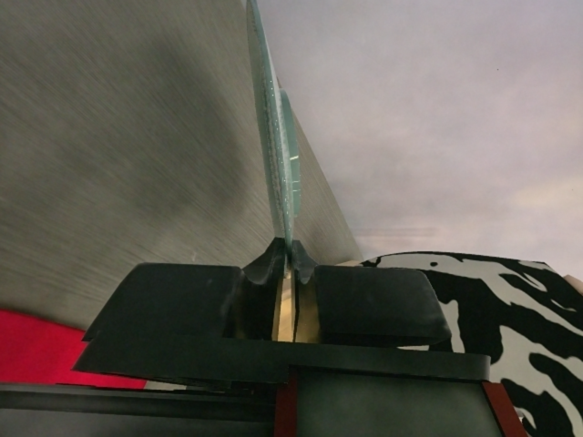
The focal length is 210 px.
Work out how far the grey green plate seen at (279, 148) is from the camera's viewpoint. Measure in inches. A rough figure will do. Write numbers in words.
four inches
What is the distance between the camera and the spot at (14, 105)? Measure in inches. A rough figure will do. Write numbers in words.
six inches
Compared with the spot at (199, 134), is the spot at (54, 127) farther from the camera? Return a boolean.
false
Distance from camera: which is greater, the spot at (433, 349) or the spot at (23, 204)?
the spot at (433, 349)
